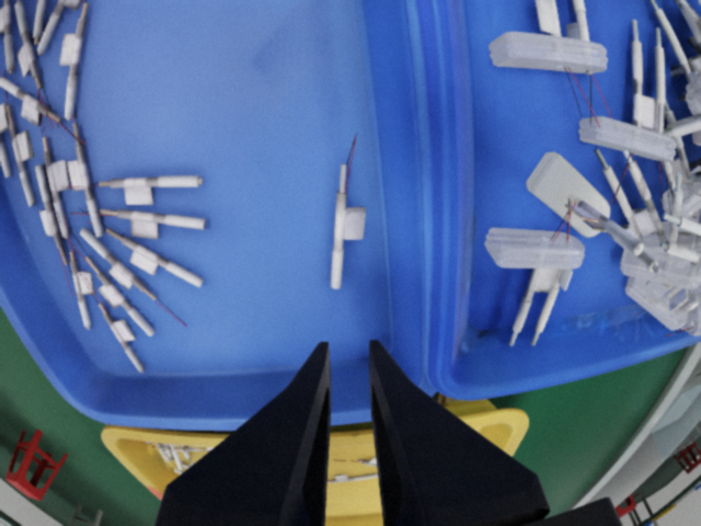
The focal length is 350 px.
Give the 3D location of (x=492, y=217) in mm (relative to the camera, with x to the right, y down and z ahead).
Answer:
(65, -21, 147)

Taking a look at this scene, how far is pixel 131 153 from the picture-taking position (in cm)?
13.1

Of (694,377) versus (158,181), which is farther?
(694,377)

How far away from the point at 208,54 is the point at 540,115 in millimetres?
141

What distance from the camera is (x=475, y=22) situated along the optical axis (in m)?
0.106

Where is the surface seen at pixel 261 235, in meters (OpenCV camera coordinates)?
(-0.041, -0.013, 0.156)

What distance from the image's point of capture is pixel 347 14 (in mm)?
112

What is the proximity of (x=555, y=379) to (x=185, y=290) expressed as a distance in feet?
0.688

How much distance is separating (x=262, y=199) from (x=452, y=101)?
9.0 centimetres

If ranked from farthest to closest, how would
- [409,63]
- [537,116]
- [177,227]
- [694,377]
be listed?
[694,377] → [177,227] → [537,116] → [409,63]

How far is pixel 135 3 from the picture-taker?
9.8 cm

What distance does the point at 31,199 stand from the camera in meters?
0.130

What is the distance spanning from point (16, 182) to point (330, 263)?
0.625ft

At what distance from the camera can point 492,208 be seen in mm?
145

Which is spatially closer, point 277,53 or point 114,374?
point 277,53

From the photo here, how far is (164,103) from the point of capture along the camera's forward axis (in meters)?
0.123

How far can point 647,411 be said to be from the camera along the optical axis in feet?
1.096

